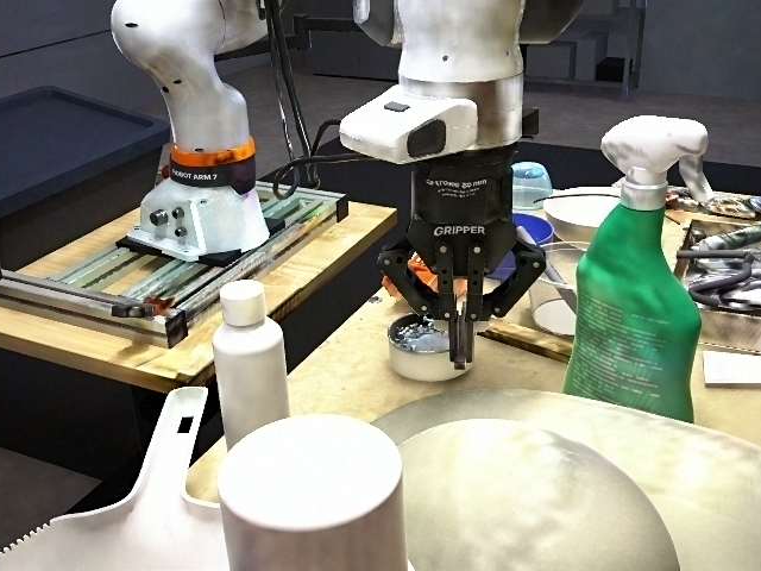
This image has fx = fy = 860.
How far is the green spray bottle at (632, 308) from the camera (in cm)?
69.5
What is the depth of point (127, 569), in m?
0.594
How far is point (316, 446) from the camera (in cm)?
29.2
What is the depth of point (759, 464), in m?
0.530
